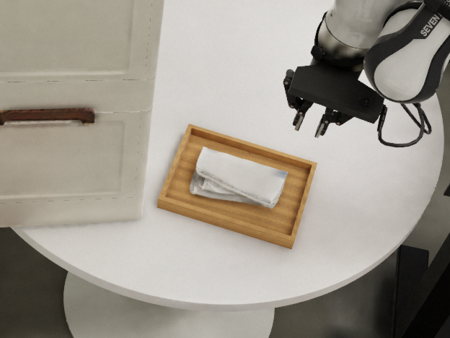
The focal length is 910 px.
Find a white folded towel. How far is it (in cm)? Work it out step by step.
Position in the image: (221, 174)
Endpoints: (195, 169), (279, 194)
Size in the image = sqrt((279 - 195)^2 + (194 - 169)^2) = 88 px
Physical size: about 15.0 cm
Depth = focal length * physical size / size in the image = 910 * 15.0 / 88 = 155.1 cm
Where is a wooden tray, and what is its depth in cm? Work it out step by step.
Position in the image: (267, 236)
Endpoints: (157, 201), (293, 243)
Size in the image = sqrt((293 - 157)^2 + (243 - 201)^2) = 142 px
Physical size: about 23.9 cm
Depth = focal length * physical size / size in the image = 910 * 23.9 / 142 = 153.2 cm
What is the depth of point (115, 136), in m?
1.35
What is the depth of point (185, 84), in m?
1.72
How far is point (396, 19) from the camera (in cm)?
117.5
